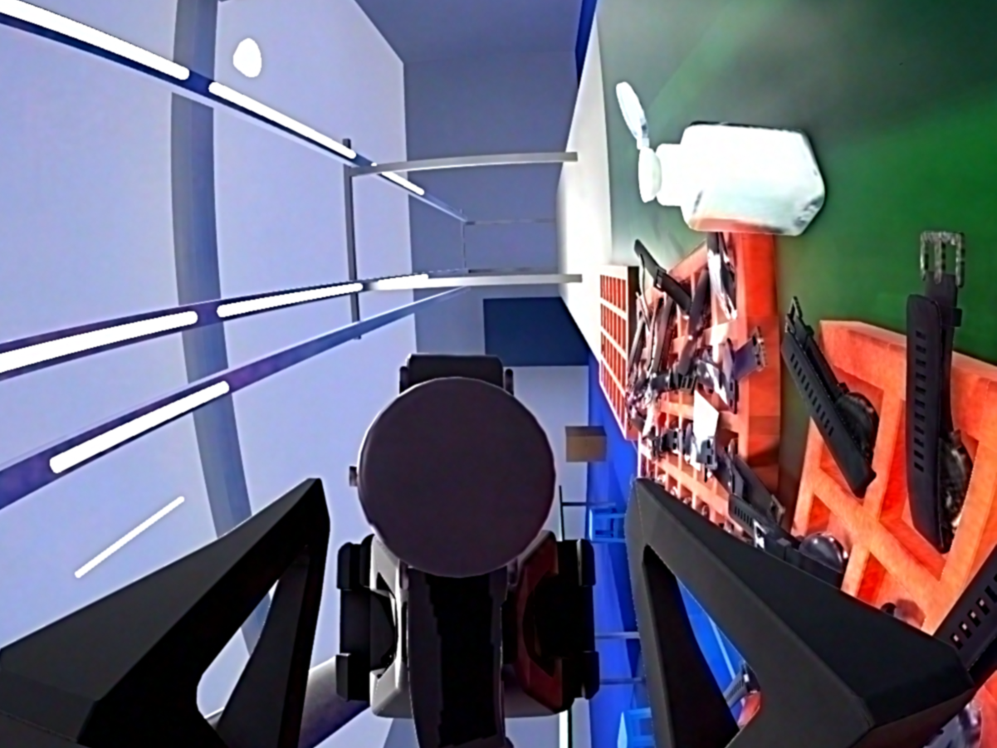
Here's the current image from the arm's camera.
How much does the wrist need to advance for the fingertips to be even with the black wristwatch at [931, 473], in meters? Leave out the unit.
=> 0.031
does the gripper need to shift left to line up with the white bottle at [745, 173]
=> no
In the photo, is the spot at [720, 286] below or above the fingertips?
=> above
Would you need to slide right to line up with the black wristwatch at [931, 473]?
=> yes
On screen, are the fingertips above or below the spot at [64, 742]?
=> above
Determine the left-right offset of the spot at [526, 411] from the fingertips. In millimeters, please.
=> right 11
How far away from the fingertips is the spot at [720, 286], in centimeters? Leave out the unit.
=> 38.4
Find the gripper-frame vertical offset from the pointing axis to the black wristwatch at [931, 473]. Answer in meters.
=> down 0.025
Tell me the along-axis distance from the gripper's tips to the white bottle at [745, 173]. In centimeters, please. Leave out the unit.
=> 23.0
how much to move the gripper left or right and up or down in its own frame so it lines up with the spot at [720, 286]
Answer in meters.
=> right 0.204, down 0.058
